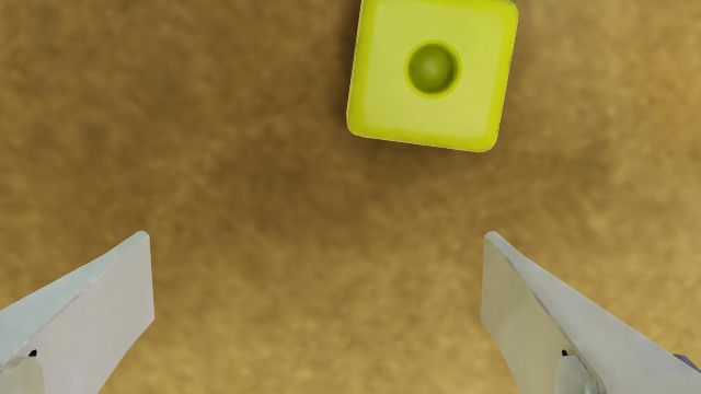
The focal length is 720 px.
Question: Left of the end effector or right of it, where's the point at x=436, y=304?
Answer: right

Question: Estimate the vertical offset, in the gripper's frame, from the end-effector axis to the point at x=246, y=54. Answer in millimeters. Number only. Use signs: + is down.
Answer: -41

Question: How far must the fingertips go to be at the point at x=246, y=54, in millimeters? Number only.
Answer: 77

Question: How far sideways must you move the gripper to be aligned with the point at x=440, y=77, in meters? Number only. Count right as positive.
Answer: +0.028

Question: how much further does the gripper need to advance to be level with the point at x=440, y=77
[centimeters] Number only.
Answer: 3.6

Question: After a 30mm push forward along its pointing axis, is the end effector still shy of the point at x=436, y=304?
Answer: yes

